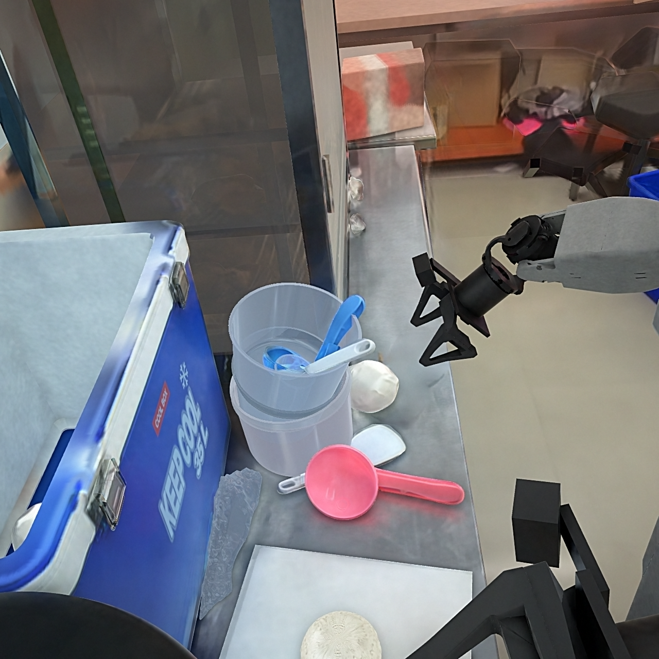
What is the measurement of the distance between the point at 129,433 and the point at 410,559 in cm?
40.8

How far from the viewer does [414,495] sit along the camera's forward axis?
86.0 cm

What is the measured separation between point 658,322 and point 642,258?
0.304 metres

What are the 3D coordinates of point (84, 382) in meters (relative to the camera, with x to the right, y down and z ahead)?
(-0.362, 0.079, 0.949)

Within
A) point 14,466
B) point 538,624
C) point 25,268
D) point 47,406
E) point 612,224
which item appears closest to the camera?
point 538,624

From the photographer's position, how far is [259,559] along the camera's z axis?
2.689ft

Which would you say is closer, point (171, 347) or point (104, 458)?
point (104, 458)

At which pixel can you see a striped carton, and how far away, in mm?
(386, 107), 1770 mm

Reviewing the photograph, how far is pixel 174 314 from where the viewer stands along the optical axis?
0.749 metres

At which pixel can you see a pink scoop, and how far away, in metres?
[330,483], 0.889 metres

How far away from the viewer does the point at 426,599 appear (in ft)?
2.485

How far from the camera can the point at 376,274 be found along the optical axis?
1296mm

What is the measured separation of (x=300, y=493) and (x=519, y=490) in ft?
1.969

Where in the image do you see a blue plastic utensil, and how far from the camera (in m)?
(352,308), 0.862 m

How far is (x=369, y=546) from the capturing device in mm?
824

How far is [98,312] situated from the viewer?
0.869 m

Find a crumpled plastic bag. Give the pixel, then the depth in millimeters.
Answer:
(223, 536), 819 millimeters

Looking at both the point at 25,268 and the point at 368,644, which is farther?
the point at 25,268

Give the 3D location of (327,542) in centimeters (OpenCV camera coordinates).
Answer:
(-0.2, 27.7, 83.5)

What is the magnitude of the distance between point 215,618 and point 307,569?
0.122 m

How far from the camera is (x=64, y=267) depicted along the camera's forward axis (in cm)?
82.6
